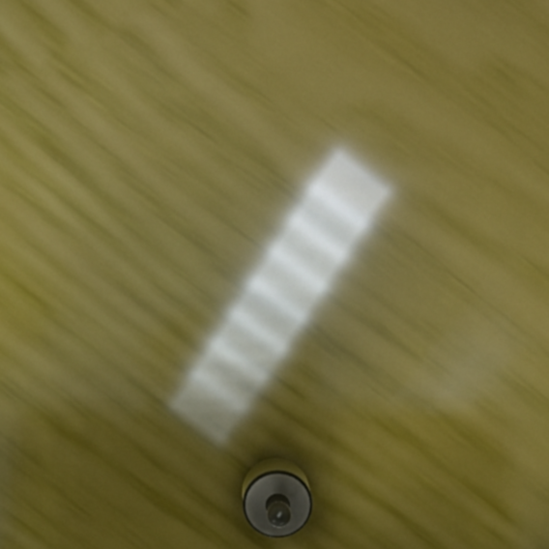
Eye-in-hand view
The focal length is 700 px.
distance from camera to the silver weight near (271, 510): 5.4 inches
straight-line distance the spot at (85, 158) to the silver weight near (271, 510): 3.2 inches
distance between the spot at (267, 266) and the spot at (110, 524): 2.6 inches
